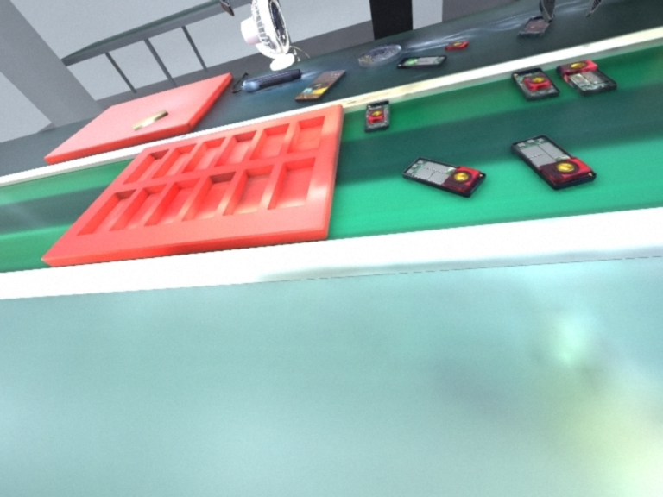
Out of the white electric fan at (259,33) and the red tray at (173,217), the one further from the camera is the white electric fan.
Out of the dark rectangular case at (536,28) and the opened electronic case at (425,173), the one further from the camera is the dark rectangular case.
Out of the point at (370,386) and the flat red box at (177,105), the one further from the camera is the flat red box at (177,105).
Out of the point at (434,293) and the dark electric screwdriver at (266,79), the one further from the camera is the dark electric screwdriver at (266,79).
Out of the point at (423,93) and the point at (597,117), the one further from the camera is the point at (423,93).
